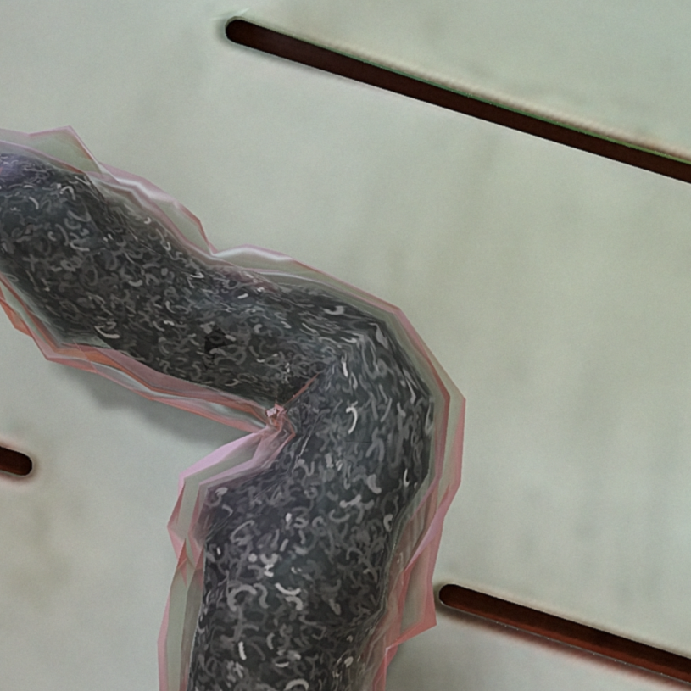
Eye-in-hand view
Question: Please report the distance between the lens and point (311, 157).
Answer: Its depth is about 0.170 metres.

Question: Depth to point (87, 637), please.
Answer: Estimated at 0.171 metres.

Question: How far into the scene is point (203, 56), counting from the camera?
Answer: It's 0.170 metres away.

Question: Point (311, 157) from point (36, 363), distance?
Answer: Around 0.061 metres.

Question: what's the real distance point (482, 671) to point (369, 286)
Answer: It's about 0.071 metres.

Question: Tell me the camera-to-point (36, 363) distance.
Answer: 0.171 metres from the camera.

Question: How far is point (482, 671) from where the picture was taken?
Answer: 0.171 metres or so.

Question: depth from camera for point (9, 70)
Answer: I'd say 0.170 metres.

